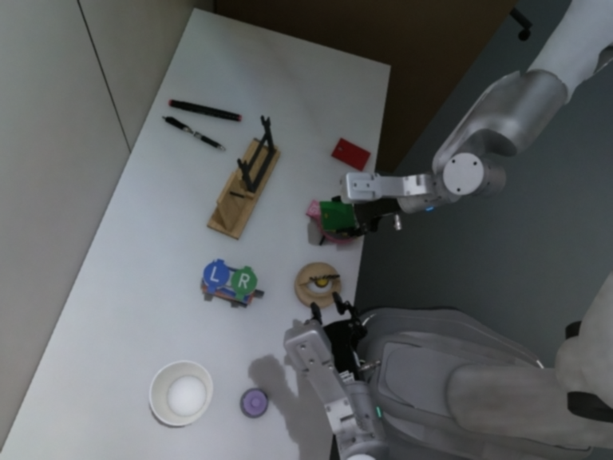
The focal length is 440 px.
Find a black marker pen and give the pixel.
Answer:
[215,112]

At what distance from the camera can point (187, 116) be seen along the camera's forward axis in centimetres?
94.5

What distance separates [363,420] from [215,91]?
76.2 cm

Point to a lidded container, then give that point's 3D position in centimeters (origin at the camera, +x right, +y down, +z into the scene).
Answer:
(239, 279), at (-11.4, 8.3, 74.8)

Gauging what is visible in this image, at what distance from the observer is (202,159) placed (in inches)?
35.85

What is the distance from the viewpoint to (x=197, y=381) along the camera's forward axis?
74.0 cm

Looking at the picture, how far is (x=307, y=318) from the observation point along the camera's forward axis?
821 millimetres

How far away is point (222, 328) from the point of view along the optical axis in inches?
30.96

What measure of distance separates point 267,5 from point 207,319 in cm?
88.6

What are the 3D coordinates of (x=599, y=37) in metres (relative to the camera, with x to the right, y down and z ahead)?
(0.407, -0.267, 0.611)

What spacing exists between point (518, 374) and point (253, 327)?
0.753 meters

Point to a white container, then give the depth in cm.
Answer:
(191, 383), 73.7 cm

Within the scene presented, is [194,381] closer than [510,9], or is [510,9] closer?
[194,381]

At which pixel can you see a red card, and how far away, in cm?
[353,159], 97.2 cm

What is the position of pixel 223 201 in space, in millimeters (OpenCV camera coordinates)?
(-143, -49, 762)

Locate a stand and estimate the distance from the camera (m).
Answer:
(240, 182), 0.893 m

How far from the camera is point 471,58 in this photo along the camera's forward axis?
4.143 ft

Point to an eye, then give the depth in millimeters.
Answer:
(303,290), 814 millimeters

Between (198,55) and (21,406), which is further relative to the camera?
(198,55)

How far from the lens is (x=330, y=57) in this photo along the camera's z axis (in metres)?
1.083

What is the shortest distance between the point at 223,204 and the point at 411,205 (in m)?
0.317

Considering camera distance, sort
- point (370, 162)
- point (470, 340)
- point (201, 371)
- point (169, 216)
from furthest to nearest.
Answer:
point (470, 340) → point (370, 162) → point (169, 216) → point (201, 371)

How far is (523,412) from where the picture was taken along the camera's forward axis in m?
1.078
